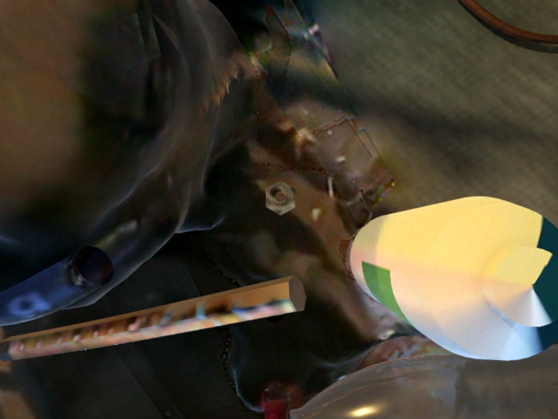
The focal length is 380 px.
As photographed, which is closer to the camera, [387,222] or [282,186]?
[387,222]

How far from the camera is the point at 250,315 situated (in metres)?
0.051

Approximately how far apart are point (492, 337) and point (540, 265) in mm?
29

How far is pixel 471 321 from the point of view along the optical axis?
0.414ft

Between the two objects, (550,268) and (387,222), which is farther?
(387,222)

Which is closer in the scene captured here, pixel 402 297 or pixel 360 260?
pixel 402 297

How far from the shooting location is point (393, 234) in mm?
172

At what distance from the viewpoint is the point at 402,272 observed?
0.475 ft

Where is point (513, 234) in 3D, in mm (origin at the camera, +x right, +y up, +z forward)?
(79, -8, 127)

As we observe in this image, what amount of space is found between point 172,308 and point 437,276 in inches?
4.00

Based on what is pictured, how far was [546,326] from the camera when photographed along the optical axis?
125 mm

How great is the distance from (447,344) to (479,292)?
0.026 meters

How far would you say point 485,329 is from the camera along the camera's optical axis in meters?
0.126

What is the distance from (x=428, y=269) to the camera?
5.18 inches

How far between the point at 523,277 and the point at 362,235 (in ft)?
0.426

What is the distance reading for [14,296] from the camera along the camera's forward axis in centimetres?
11.2

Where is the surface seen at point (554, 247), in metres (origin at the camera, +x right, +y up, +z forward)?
(0.093, -0.013, 0.128)

